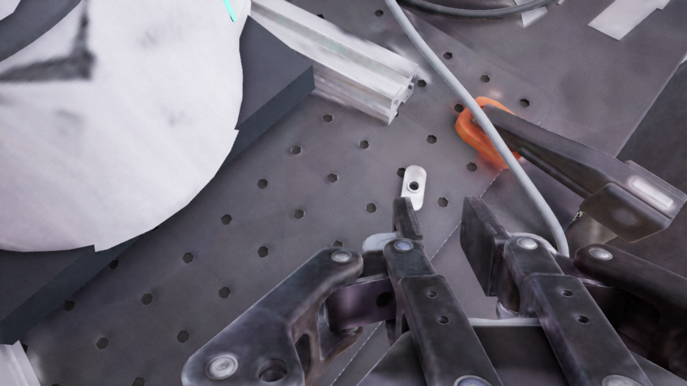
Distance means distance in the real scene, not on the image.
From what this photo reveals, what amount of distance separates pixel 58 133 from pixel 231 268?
9.8 centimetres

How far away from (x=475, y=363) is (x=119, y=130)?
12.7 cm

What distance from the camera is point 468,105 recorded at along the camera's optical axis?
215 millimetres

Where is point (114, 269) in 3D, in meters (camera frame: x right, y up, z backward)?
(-0.108, -0.036, -0.205)

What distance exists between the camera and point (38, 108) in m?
0.120

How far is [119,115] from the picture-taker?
13.9 centimetres

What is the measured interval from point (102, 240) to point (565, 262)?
0.539 ft

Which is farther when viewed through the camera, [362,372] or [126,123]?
[362,372]

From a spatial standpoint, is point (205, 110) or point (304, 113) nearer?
point (205, 110)

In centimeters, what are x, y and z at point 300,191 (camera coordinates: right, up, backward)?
(-2.2, 0.1, -21.8)

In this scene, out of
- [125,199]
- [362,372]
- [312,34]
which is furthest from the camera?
[312,34]

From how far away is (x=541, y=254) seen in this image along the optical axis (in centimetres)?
12.0

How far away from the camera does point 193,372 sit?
83 mm

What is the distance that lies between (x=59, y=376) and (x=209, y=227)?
8.8cm

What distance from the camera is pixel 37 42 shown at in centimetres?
10.9

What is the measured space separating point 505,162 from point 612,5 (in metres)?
0.156

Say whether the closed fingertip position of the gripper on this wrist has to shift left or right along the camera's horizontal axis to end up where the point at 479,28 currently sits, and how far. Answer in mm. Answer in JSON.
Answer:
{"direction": "right", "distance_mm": 49}

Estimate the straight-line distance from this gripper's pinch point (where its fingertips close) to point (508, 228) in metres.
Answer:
0.069

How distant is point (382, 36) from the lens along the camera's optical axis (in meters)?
0.255

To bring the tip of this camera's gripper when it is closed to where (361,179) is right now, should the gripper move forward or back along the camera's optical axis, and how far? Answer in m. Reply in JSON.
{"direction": "forward", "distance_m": 0.048}

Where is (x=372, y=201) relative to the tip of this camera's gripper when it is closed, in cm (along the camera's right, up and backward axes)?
(-2.2, 0.6, -4.3)

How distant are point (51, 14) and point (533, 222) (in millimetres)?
214

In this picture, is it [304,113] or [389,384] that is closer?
[389,384]

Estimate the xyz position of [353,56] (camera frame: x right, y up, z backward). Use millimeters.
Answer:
(6, 72, -228)

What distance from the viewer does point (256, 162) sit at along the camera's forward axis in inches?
8.84

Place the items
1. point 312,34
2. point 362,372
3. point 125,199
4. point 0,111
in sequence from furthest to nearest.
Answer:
1. point 312,34
2. point 362,372
3. point 125,199
4. point 0,111

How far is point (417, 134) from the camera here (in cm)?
22.9
